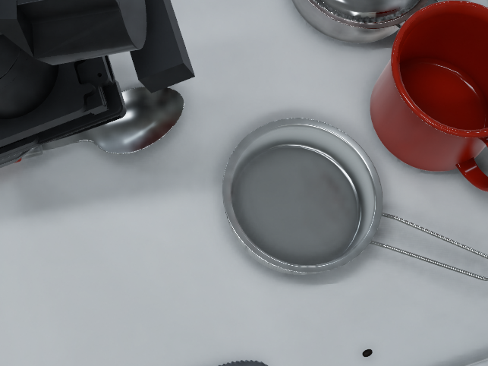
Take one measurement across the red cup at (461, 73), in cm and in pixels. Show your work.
Real size: about 11.1 cm
Edges: (429, 170), (485, 6)
Size in pixels = sqrt((485 - 429)^2 + (170 - 6)^2) = 173 px
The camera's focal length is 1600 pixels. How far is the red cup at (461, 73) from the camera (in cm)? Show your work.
Distance from the camera = focal length * real size / size in pixels = 1600 * 11.1 / 173 = 102.7 cm
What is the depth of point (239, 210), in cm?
100.4
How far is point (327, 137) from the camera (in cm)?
101.1
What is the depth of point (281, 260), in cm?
96.8
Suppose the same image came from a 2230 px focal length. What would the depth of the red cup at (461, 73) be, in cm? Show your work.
Distance from the camera = focal length * real size / size in pixels = 2230 * 11.1 / 173 = 143.1 cm
